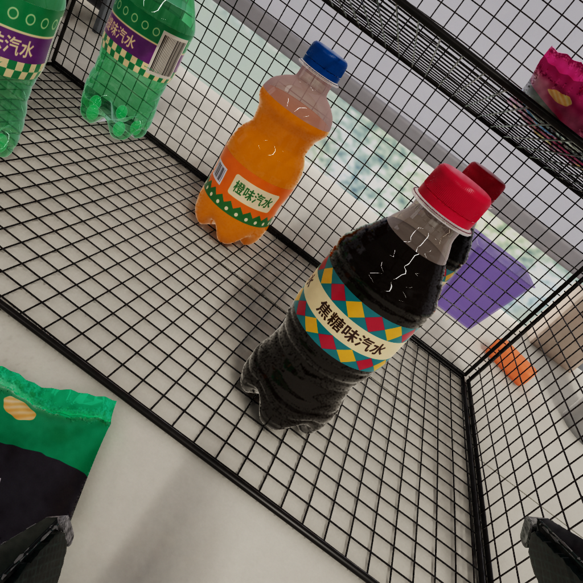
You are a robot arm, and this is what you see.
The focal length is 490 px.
What lateral offset do the fingertips have to make up to be aligned with the black wire rack at pixel (324, 545)?
Answer: 0.014 meters to the right.
If the end effector wanted to touch the green soda bottle at pixel (148, 42), how should it shift along each of its own axes?
Answer: 0.107 meters to the left, 0.087 meters up, 0.349 meters forward.
Per the end effector's camera, does it need to go up or down to point at the orange soda bottle at pixel (296, 106)?
Answer: Up.
What two moves in the plane perpendicular to the gripper's axis would put the TCP in line with the spot at (421, 525)?
Answer: 0.072 meters to the right, 0.163 meters down.
Given the gripper's current pointing direction, how far ahead of the fingertips is the orange soda bottle at pixel (296, 106)?
Answer: 0.286 meters.
Distance from the jaw tips to the cola bottle at pixel (362, 300) along the approach axis?
Answer: 0.132 meters.
